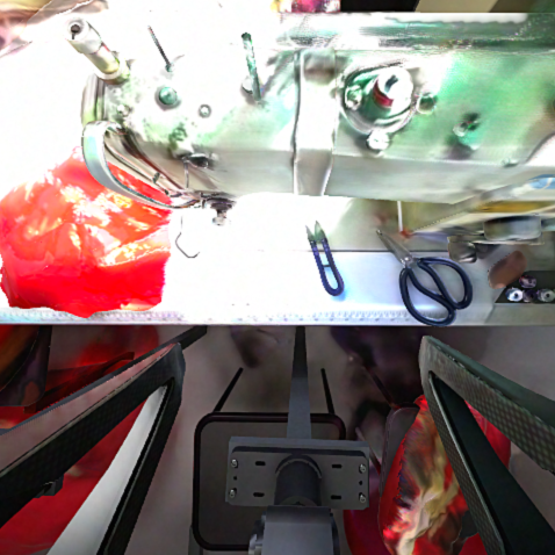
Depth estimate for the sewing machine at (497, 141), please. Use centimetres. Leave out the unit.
12.8
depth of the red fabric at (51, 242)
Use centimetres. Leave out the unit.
40.6
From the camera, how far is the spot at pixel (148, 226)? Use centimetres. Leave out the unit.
39.3
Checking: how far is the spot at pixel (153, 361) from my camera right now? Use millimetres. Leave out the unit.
91
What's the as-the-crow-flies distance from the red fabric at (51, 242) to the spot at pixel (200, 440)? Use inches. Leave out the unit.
26.6
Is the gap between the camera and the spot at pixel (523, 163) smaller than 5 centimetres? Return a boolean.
false
